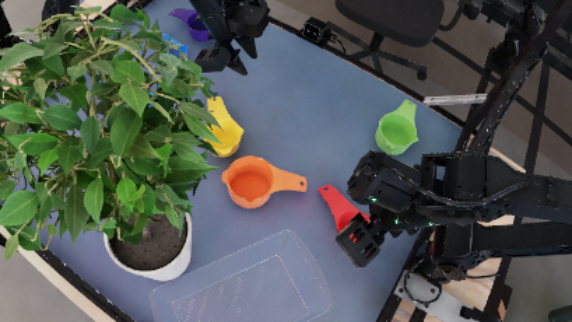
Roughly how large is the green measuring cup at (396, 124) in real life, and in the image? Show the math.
Actual span ≈ 7.8 cm
Edges: (388, 113), (410, 144)
Span in pixels = √((410 − 388)² + (144 − 113)²) = 38 px
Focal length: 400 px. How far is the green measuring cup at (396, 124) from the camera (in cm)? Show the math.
Depth = focal length × actual span / span in pixels = 400 × 7.8 / 38 = 82.1 cm
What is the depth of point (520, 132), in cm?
198.9
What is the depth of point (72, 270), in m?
0.613
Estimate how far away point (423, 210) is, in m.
0.421
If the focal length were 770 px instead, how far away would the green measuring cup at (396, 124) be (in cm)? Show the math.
Depth = focal length × actual span / span in pixels = 770 × 7.8 / 38 = 158.1 cm
